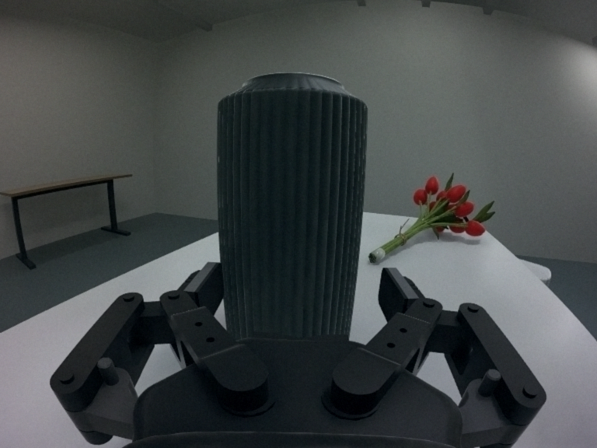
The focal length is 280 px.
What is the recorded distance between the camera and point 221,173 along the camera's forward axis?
155 mm

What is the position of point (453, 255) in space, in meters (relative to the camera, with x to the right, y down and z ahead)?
(0.271, 0.055, 0.438)

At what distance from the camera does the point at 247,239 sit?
5.81 inches

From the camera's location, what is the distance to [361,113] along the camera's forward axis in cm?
14.8

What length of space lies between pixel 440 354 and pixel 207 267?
7.82 inches

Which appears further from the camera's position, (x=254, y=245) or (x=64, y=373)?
(x=254, y=245)

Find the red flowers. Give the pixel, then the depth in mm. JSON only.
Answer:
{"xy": [437, 216], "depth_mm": 520}

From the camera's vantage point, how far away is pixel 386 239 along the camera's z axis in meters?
0.52

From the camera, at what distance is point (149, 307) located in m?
0.10

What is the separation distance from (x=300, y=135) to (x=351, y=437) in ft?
0.41

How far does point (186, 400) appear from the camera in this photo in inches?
2.13

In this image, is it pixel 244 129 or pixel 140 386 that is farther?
pixel 140 386

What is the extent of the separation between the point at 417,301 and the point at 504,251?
505mm

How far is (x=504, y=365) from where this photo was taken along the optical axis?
6.0 cm

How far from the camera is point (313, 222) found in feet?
0.46

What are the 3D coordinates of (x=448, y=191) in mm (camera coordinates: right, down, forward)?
(308, -66, 516)

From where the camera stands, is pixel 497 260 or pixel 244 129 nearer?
pixel 244 129

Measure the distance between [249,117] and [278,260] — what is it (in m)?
0.07
